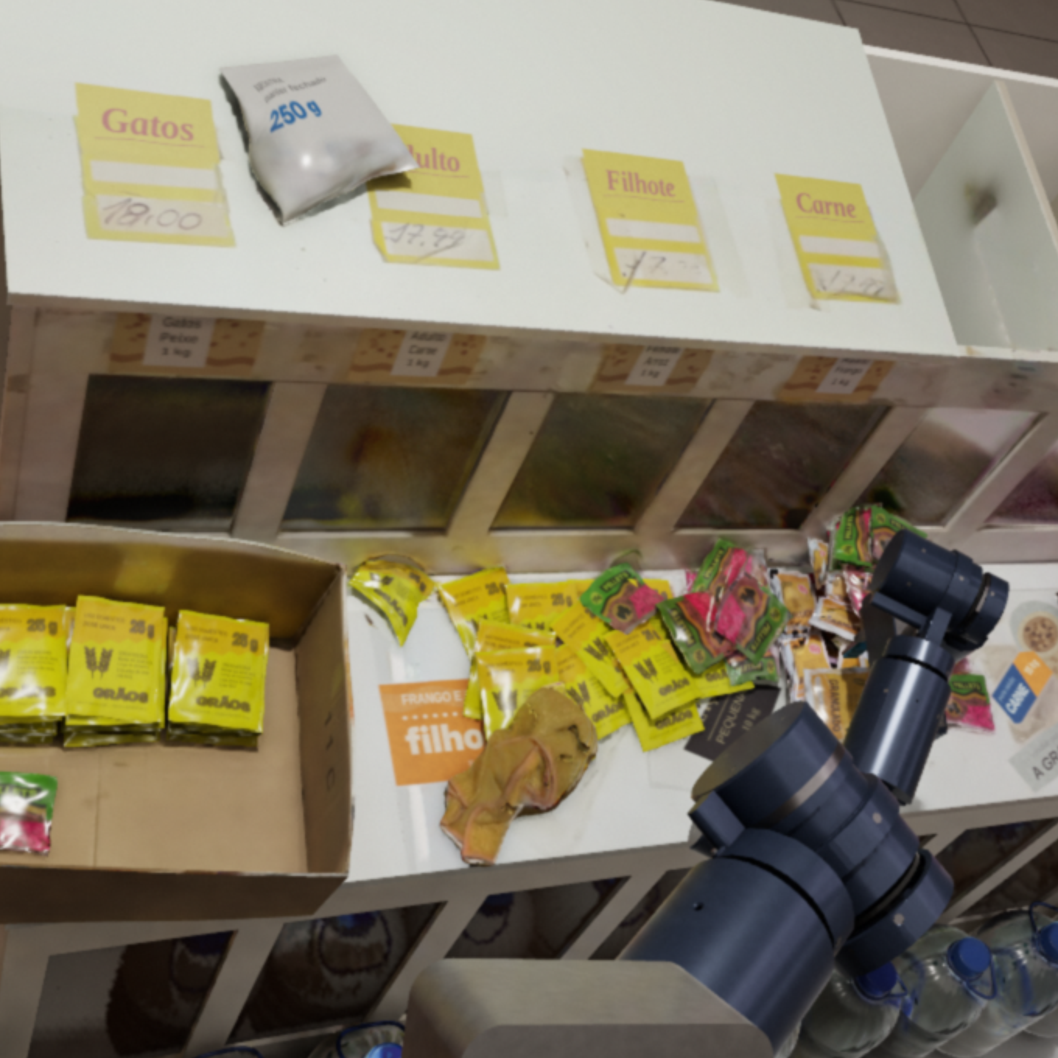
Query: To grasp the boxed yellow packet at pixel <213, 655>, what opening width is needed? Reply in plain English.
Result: About 0.08 metres, judging by the image.
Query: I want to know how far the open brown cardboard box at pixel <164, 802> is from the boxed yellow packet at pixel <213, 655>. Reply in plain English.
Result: My estimate is 0.14 metres.
